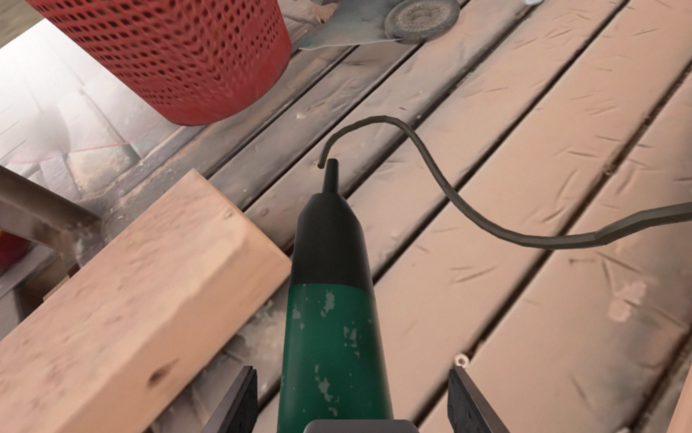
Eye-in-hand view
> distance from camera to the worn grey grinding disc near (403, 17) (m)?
0.363
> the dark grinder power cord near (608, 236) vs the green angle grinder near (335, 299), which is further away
green angle grinder
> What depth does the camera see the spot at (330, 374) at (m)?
0.148
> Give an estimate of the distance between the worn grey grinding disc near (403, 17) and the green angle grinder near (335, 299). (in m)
0.343
